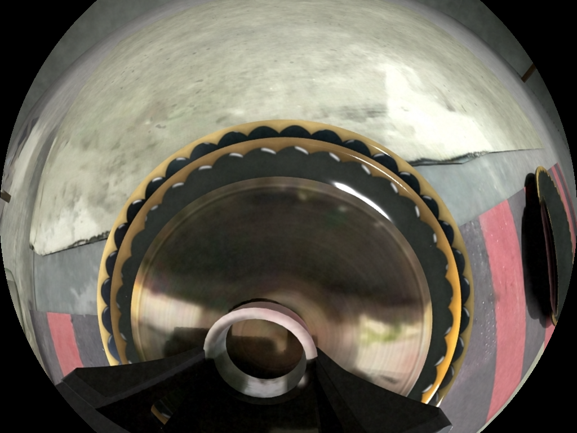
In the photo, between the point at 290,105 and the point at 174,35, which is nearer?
the point at 290,105

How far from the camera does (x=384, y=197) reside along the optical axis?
5.87 inches

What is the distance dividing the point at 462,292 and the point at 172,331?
0.779ft

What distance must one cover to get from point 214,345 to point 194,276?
2.48 inches

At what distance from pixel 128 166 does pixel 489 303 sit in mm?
468

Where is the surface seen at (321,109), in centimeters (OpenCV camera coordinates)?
(3.7, -12.0, 20.0)

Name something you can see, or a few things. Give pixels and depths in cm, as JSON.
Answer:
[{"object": "small ring", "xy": [258, 393], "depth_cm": 6.8}]

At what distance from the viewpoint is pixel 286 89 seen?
0.211 m

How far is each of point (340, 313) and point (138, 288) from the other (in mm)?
144

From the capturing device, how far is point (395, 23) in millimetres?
347

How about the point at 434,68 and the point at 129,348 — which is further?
the point at 434,68

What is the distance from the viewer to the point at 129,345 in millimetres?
107

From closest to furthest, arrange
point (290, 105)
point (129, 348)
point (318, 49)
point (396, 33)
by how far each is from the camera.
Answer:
point (129, 348) < point (290, 105) < point (318, 49) < point (396, 33)

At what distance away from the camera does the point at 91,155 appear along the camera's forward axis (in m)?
0.194

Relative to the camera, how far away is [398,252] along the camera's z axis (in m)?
0.117

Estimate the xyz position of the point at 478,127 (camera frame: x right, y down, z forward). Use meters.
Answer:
(0.334, -0.156, 0.210)

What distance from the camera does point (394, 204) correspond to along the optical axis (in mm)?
147

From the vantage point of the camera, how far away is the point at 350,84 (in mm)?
217
